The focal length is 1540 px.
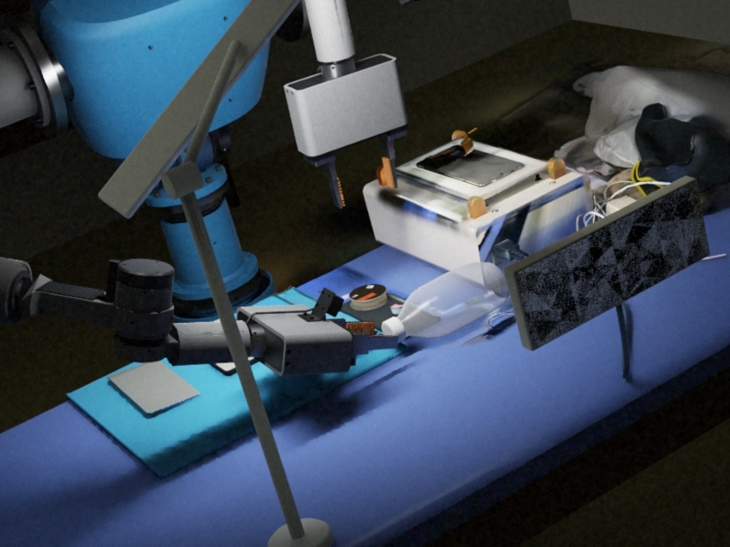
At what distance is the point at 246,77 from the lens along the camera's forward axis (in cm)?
205.8

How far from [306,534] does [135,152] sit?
17.00 inches

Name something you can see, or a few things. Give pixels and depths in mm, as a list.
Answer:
- spool [370, 298]: 1945 mm
- black glove [702, 150]: 1966 mm
- clear plastic bottle [453, 310]: 1824 mm

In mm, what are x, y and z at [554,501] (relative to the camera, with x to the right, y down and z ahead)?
(200, 241, 1627)

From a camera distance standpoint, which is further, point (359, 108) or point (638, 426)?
point (359, 108)

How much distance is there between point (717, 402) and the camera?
5.636 ft

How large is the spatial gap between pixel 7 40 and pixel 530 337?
81.3 cm

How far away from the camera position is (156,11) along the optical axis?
189.4 cm

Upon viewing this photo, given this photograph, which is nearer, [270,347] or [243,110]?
[270,347]

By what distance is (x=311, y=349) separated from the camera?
5.568ft

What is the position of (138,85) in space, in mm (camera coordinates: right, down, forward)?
(-286, -237, 1952)

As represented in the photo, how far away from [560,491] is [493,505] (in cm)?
8.6

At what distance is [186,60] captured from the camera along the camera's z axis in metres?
1.966

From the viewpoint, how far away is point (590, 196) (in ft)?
6.456

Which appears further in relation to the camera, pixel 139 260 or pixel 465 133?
pixel 465 133

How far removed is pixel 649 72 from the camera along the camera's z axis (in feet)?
7.154

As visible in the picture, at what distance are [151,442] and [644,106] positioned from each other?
0.821m

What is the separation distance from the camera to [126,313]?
1.635 metres
